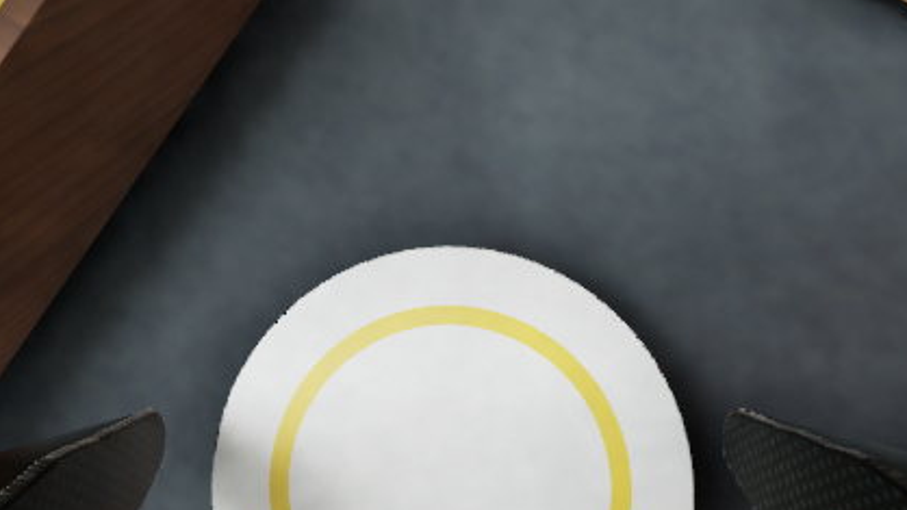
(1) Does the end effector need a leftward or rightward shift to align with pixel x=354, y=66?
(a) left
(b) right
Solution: a
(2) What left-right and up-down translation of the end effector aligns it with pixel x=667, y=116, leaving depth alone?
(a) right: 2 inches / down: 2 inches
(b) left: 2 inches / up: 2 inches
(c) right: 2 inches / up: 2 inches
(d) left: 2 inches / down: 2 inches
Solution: c
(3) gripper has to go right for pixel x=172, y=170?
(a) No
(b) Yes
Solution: a
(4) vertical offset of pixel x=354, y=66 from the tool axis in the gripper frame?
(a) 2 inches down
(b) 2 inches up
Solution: b
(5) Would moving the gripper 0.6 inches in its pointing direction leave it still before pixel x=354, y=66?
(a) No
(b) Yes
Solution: b
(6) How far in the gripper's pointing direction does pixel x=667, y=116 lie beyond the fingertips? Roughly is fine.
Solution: 1 inch.
